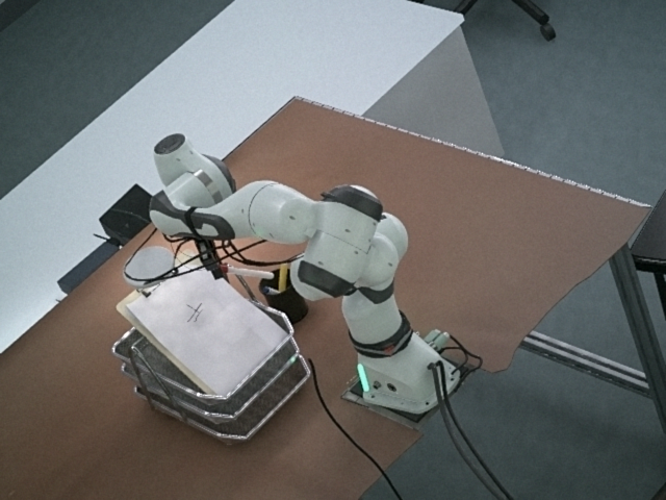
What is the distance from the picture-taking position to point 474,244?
468.3cm

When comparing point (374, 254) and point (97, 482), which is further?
point (97, 482)

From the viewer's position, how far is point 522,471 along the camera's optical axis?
5.154m

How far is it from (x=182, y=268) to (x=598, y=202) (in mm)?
953

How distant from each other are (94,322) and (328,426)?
2.645 feet

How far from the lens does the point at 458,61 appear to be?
19.140ft

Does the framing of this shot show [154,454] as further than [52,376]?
No

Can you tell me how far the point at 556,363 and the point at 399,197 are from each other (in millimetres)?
784

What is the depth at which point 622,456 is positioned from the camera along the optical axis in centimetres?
508.1

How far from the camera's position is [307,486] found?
167.82 inches

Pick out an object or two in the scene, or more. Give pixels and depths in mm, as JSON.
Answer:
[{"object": "silver mesh desk tray", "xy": [204, 410], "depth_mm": 4447}, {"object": "thick cable", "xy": [442, 414], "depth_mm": 4241}, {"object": "beige clipboard", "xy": [133, 295], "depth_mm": 4441}]

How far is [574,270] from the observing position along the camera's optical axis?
450.3cm

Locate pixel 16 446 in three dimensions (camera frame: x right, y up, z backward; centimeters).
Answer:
(-71.7, -44.4, -466.8)

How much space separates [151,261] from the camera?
14.462ft

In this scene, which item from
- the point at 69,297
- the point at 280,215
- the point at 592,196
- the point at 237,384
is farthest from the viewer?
the point at 69,297

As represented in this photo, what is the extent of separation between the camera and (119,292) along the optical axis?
16.348ft

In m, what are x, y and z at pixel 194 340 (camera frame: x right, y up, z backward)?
(-0.296, -0.192, -4.398)

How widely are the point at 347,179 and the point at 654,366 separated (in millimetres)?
865
